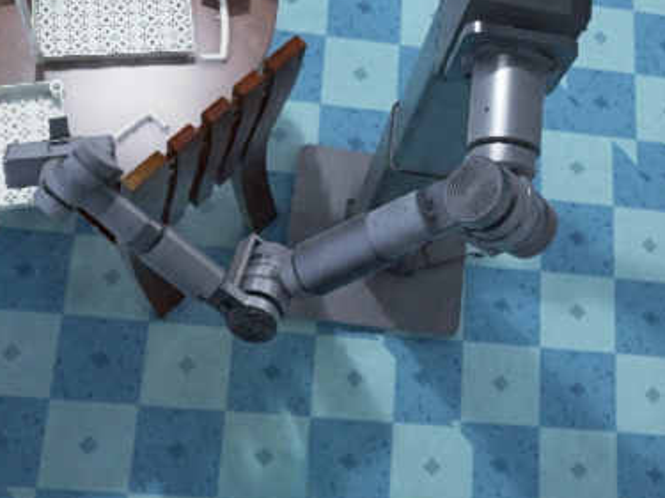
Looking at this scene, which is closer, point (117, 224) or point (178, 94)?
point (117, 224)

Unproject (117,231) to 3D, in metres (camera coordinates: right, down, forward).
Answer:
(-0.282, -0.024, 1.454)

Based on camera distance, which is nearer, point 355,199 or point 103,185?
point 103,185

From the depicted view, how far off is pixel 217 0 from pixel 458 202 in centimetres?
98.2

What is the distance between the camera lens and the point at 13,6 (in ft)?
7.024

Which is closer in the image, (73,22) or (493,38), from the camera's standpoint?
(493,38)

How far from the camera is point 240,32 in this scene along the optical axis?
217.8cm

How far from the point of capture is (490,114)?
144.8 cm

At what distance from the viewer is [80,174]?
141.2 cm

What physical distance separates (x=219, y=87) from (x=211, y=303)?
28.74 inches

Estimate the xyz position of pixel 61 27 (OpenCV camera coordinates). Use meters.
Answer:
(-0.524, -0.430, 2.131)

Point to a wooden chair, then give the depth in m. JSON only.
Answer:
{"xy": [240, 144], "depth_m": 2.246}

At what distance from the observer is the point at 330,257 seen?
58.36 inches

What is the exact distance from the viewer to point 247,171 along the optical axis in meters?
2.599

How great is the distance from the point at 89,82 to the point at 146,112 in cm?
12.7

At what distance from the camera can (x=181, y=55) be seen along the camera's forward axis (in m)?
2.150

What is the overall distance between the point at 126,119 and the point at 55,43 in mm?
208

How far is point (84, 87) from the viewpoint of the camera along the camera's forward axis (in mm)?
2109
